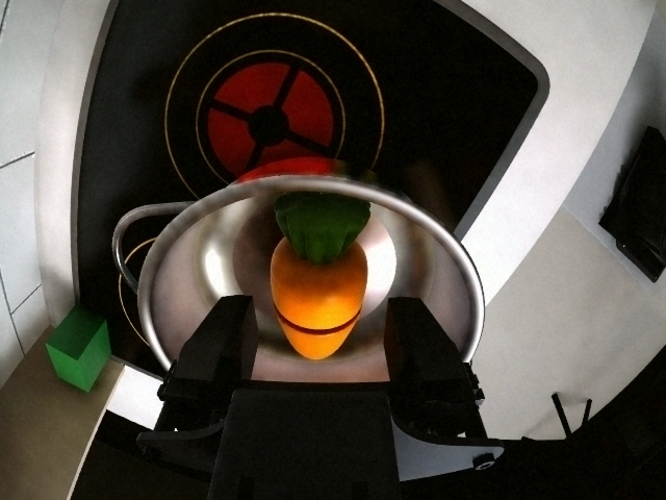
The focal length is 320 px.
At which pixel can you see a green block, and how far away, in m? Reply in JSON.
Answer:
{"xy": [90, 352], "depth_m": 0.150}

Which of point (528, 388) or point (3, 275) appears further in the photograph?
point (528, 388)

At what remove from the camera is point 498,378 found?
1.320 ft

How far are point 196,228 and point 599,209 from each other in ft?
1.239

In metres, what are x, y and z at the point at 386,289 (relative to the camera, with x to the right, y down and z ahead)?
(0.026, 0.019, 0.154)

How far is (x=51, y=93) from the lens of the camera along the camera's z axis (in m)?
0.102

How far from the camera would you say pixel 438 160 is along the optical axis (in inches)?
4.88

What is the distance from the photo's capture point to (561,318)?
13.65 inches

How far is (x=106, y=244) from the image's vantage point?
0.141 meters

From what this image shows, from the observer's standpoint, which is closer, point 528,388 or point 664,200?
point 664,200

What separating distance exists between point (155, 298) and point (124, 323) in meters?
0.107

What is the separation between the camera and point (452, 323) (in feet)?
0.389

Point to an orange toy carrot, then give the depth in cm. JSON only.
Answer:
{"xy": [315, 347], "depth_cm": 12.6}

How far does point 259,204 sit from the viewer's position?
132 millimetres

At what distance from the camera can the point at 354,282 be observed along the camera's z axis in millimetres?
108

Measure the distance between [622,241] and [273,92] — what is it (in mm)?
395

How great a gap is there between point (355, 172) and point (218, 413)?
0.283 ft

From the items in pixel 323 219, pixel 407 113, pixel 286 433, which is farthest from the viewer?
pixel 407 113

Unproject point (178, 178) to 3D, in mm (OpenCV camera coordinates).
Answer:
(-68, -31, 126)
